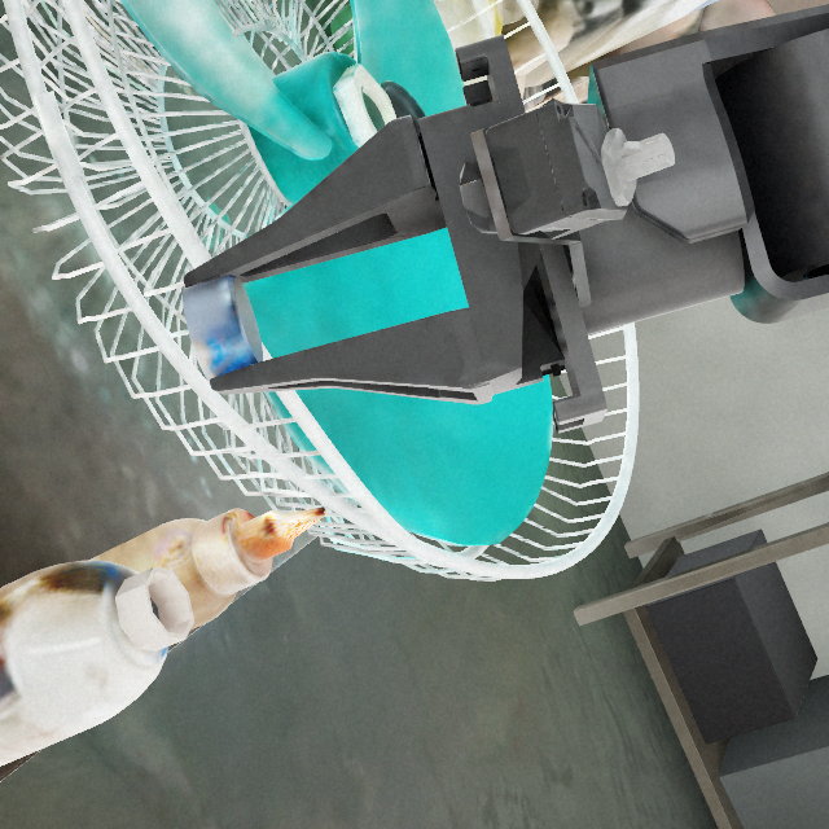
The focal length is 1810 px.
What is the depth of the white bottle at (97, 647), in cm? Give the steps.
Real size ≈ 4.8 cm
Edges: (97, 561), (97, 725)
Size in the image = 725 - 561 = 164 px
Depth = focal length · real size / size in the image = 1810 · 4.8 / 164 = 53.0 cm
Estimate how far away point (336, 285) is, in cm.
74.7
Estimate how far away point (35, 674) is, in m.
0.511
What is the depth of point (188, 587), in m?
0.583
